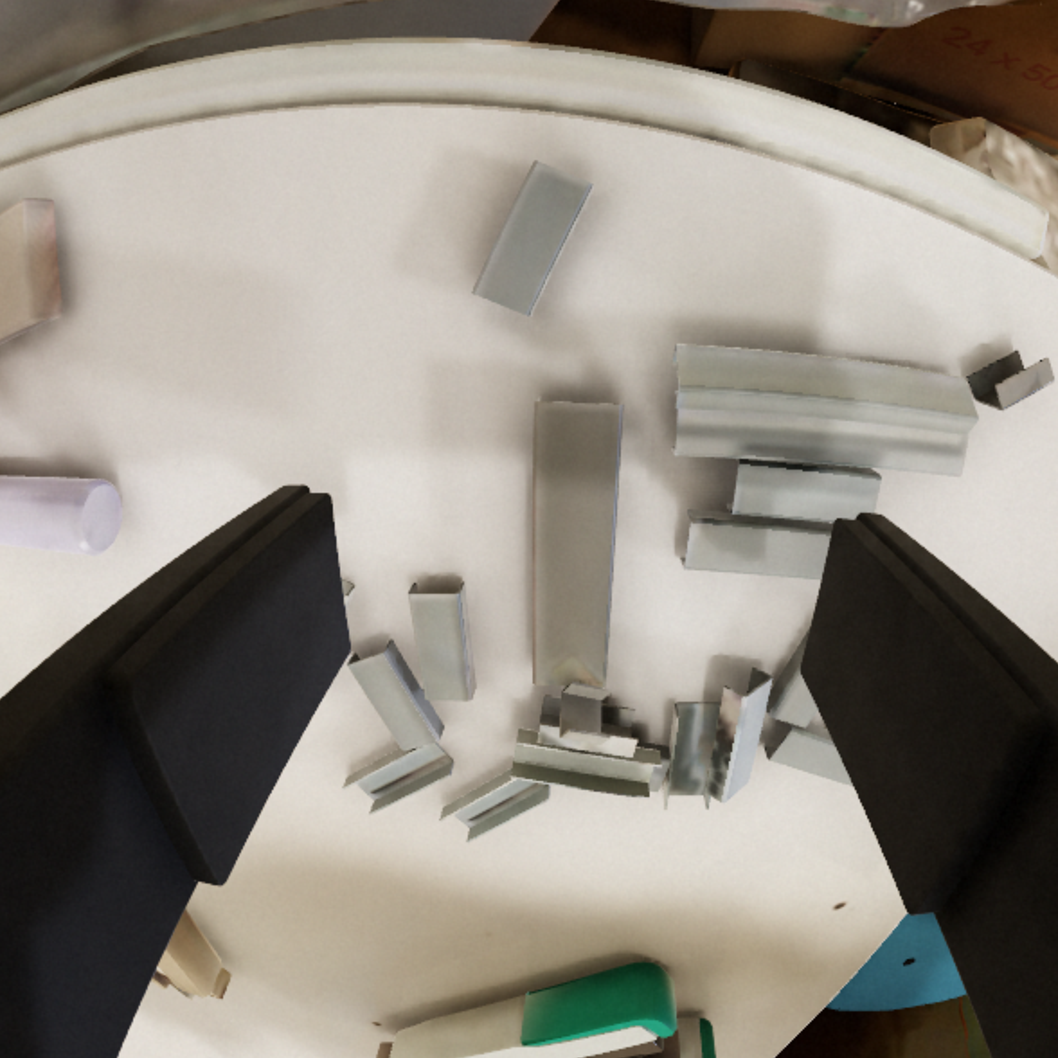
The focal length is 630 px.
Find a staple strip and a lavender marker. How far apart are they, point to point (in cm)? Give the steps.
Staple strip: pixel (560, 499), depth ≈ 9.5 cm
Lavender marker: pixel (45, 508), depth ≈ 8.5 cm
Difference across the image ≈ 9.8 cm
Depth difference = 9.5 − 8.5 = 1.0 cm
Distance = √(difference across the image² + depth difference²) = √(9.8² + 1.0²) = 9.9 cm
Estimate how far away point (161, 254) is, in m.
0.078
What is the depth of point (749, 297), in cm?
8.6
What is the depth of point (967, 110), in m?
0.344
